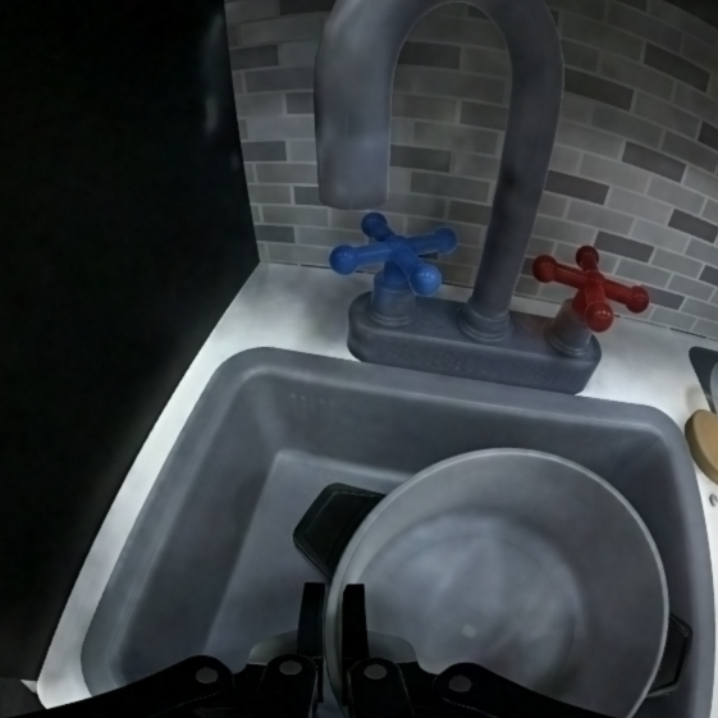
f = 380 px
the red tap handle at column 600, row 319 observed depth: 12.3 centimetres.
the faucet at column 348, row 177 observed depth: 7.9 centimetres.
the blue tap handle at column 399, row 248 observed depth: 14.8 centimetres.
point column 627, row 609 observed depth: 10.0 centimetres.
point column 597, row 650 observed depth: 10.4 centimetres.
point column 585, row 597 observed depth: 13.0 centimetres.
